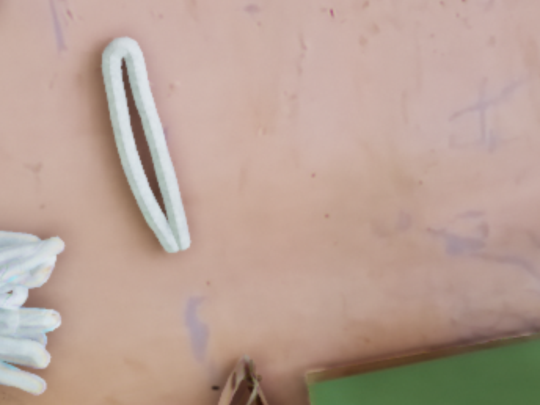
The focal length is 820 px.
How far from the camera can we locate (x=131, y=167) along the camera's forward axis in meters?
0.338

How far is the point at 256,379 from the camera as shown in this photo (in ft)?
1.251

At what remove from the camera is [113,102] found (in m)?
0.327

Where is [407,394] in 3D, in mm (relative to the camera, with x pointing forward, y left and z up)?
(366, -61, -86)

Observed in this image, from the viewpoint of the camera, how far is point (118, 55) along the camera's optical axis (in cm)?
31.9

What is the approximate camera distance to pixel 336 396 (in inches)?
14.74

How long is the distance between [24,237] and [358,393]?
163 mm

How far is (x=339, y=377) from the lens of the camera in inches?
15.20

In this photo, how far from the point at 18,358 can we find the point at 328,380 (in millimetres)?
141

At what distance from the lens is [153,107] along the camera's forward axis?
1.083ft

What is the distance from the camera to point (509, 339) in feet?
1.275

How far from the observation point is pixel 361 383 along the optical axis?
1.243ft

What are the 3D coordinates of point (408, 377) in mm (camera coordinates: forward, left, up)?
(377, -64, -80)

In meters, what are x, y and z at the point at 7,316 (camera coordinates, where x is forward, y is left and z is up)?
(0.359, 0.114, -0.049)
